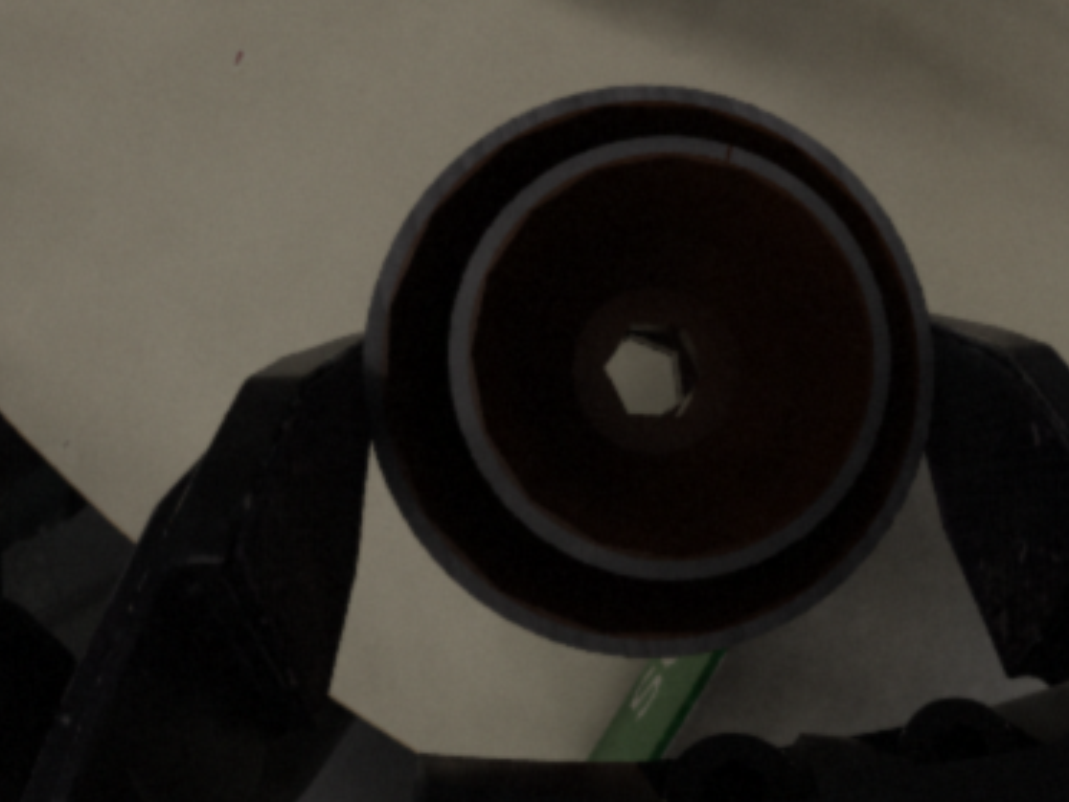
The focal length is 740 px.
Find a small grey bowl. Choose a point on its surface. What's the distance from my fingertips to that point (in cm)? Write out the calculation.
Where the fingertips would meet: pixel (648, 342), depth ≈ 10.5 cm
Small grey bowl: pixel (739, 300), depth ≈ 11.7 cm
Ahead = object depth - fingertip depth = 11.7 - 10.5 = 1.2 cm
Right of the fingertips ≈ 1.6 cm
Down from the fingertips ≈ -0.6 cm
Total distance = √(ahead² + right² + down²) = √(1.2² + 1.6² + (-0.6)²) = 2.1 cm
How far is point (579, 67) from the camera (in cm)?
26.6
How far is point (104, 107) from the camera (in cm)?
26.8
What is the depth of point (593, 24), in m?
0.271
